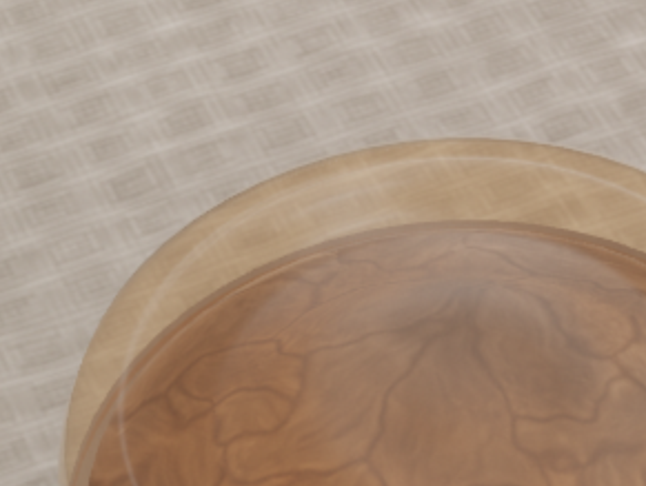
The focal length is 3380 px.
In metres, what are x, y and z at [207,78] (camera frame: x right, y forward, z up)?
(-0.016, 0.480, 0.023)

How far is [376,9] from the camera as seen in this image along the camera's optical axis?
19.24 inches

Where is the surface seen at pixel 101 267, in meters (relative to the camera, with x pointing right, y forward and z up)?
(-0.030, 0.455, -0.003)

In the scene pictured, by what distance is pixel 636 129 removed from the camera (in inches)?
18.46

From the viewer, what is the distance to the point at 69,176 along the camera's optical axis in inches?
18.42

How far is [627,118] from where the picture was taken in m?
0.471

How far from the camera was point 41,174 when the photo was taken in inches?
18.44

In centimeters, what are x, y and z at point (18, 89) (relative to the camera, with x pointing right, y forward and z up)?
(-4.3, 48.1, 2.2)

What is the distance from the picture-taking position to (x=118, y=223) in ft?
1.513

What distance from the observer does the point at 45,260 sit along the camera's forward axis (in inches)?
17.99

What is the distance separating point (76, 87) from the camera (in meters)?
0.480

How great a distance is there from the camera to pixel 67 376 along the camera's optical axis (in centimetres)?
44.2
